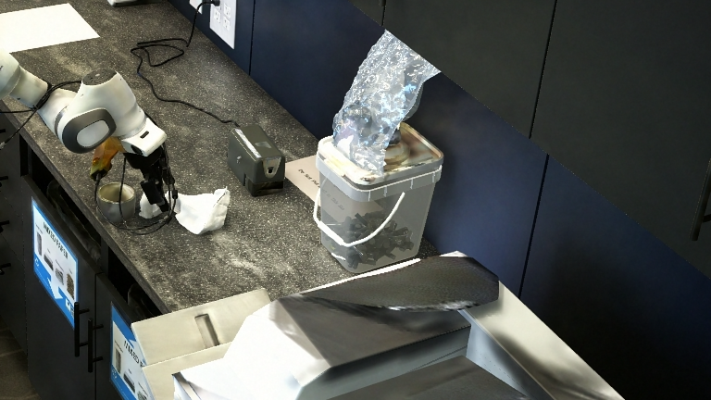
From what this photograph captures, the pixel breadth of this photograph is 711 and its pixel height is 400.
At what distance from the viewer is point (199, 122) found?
3527mm

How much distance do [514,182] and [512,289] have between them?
0.773 ft

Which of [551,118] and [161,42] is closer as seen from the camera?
[551,118]

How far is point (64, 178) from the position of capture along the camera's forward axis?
3261 millimetres

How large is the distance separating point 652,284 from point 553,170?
1.022 feet

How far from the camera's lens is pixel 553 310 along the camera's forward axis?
2.850 m

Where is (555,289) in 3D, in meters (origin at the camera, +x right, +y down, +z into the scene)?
(0.396, 0.177, 2.827)

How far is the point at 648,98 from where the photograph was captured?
200.9 centimetres

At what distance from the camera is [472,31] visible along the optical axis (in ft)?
7.637

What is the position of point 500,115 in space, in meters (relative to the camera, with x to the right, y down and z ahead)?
(0.234, -0.137, 2.313)

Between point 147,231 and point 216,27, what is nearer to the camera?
point 147,231

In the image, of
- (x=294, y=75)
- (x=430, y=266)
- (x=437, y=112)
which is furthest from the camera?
(x=294, y=75)

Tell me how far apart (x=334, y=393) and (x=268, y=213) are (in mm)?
938

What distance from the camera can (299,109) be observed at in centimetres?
356.2

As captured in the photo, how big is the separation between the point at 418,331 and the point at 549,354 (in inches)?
8.70

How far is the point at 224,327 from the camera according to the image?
109.80 inches

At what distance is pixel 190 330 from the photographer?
9.059 ft
